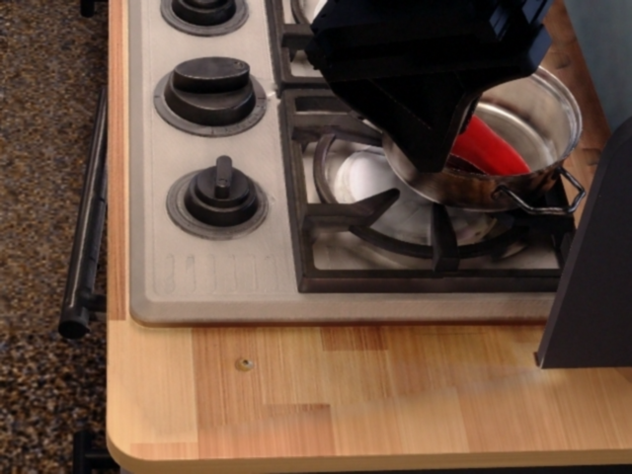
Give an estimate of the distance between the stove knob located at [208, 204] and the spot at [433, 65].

16.3 cm

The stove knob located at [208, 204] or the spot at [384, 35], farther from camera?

The stove knob located at [208, 204]

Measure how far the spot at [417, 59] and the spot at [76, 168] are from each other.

97.4 cm

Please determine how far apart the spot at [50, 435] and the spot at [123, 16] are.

54.4 cm

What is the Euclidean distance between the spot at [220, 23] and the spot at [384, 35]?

25.3 cm

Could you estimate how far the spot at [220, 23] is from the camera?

80.3 cm

